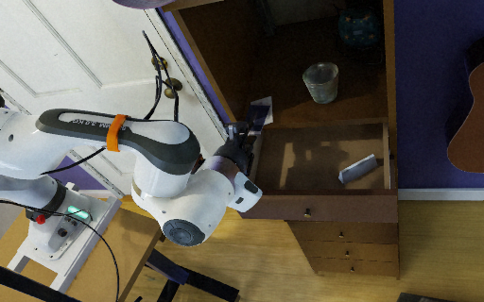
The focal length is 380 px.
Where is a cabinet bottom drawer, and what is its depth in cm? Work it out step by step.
Position in the image: (350, 269)
Edges: (310, 264), (398, 269)
Span in pixels = sqrt((398 - 310)**2 + (269 - 264)**2) = 88 px
Real span ~ 35.2 cm
Distance = focal length * real span / span in pixels = 380 * 35.2 / 88 = 152.0 cm
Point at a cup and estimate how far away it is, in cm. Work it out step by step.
Position in the image: (323, 81)
Edges: (320, 62), (320, 103)
Span in pixels = 103 - 62 = 41 px
Real span ~ 9.3 cm
Distance = focal length * real span / span in pixels = 380 * 9.3 / 41 = 86.2 cm
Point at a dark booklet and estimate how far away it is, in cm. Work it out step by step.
Position in the image: (263, 108)
Edges: (245, 116), (272, 115)
Span in pixels = sqrt((272 - 245)**2 + (116 - 115)**2) = 27 px
Real span ~ 6.6 cm
Distance = focal length * real span / span in pixels = 380 * 6.6 / 27 = 92.9 cm
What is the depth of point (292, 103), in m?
0.912
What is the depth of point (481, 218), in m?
1.660
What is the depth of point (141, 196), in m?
0.654
